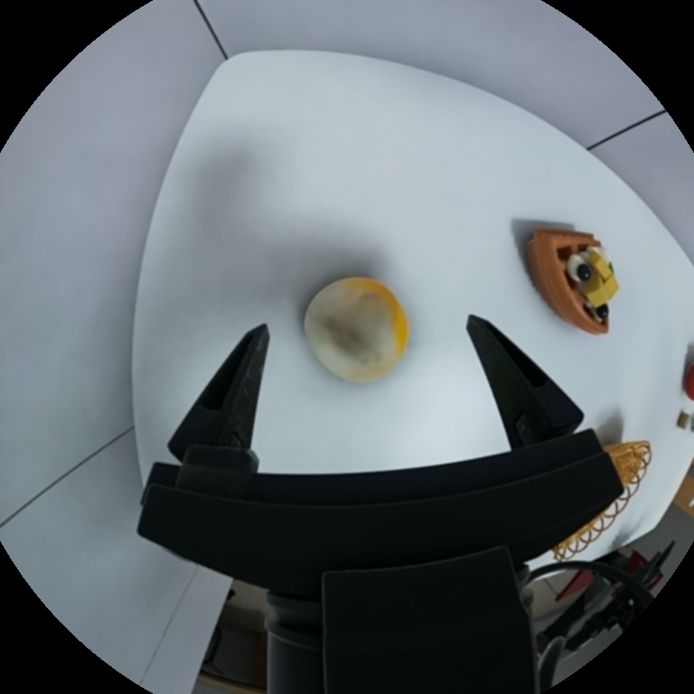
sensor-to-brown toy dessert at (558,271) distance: 153 millimeters
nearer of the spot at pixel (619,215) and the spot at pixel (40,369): The spot at pixel (40,369)
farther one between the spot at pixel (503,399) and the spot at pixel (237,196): The spot at pixel (237,196)
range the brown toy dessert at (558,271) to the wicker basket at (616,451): 238 millimeters
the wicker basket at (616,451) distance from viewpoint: 189 millimeters
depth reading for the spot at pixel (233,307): 193 millimeters
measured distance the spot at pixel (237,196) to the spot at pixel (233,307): 88 millimeters
